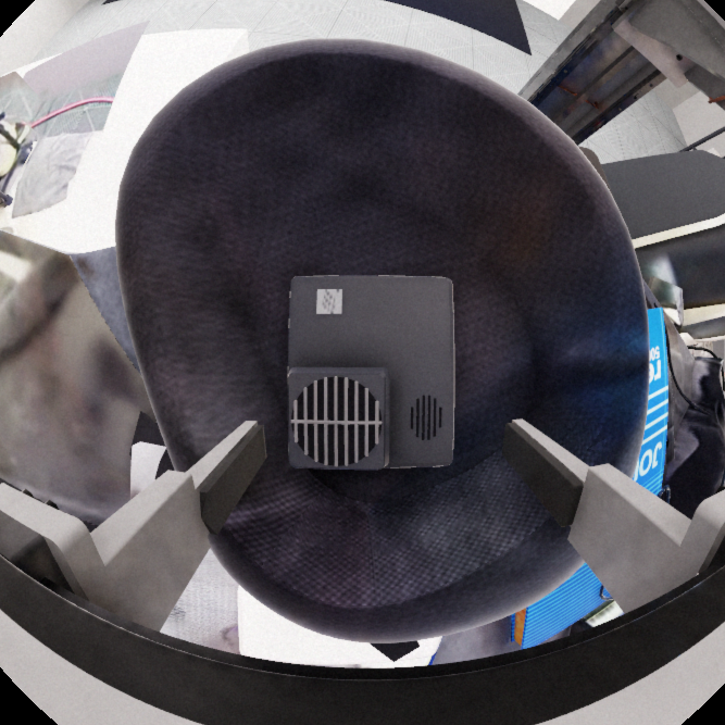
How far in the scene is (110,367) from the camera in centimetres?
16.9

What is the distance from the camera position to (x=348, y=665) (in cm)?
18.4

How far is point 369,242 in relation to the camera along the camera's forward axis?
17.5 centimetres

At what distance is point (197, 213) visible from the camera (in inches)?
5.95

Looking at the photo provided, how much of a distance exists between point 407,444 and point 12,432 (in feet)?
0.913

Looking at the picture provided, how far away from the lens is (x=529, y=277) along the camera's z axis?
0.163m

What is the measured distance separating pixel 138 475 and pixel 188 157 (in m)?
0.179

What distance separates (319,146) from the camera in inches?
6.24

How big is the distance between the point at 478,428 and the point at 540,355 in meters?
0.054

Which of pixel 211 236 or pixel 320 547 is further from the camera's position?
pixel 211 236

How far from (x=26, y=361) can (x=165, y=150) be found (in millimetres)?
176

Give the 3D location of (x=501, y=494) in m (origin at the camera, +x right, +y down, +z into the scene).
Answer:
(0.068, 0.065, 0.146)

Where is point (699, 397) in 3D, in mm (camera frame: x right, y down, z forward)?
(403, 46, 254)

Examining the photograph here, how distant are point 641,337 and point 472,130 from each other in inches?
5.53

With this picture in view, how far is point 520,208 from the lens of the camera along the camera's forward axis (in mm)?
150

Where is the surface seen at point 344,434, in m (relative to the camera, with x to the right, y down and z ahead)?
(-0.007, 0.028, 0.129)

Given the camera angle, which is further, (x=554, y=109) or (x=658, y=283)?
(x=658, y=283)

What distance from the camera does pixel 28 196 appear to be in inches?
28.67

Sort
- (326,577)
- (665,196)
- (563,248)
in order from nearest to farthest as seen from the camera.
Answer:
(326,577), (563,248), (665,196)

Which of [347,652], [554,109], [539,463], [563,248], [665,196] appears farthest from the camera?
[665,196]

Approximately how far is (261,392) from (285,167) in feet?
0.410

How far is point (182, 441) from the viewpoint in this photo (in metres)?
0.129
